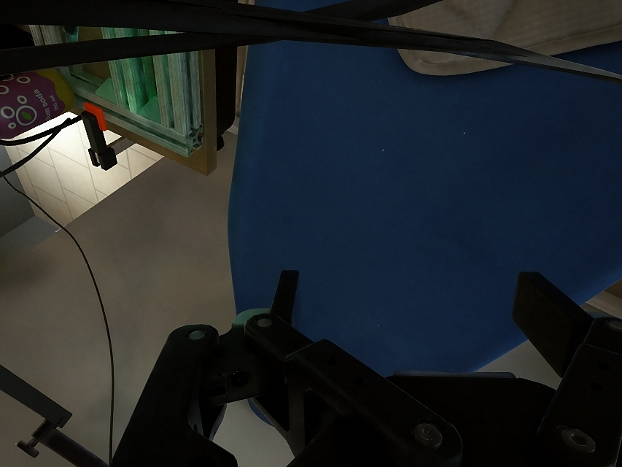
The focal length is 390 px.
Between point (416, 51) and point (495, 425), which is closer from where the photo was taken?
point (495, 425)

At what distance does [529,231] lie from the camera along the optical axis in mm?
310

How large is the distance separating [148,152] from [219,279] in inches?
45.08

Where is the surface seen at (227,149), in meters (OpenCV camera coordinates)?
(-0.300, -0.301, 1.413)

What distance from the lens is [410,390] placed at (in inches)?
3.59

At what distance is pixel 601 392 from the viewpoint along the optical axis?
8.1 centimetres

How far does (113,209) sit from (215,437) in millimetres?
694

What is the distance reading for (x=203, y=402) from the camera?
11.1 cm

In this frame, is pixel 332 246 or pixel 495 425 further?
pixel 332 246

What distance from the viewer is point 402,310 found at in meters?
0.43

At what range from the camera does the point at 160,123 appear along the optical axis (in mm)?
519

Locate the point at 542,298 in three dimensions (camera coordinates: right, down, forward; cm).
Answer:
(8.0, 2.2, 13.5)

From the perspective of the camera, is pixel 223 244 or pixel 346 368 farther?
pixel 223 244

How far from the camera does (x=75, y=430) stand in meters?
0.76

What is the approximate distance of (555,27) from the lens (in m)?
0.22

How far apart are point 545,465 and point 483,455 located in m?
0.01

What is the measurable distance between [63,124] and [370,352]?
54.9 centimetres
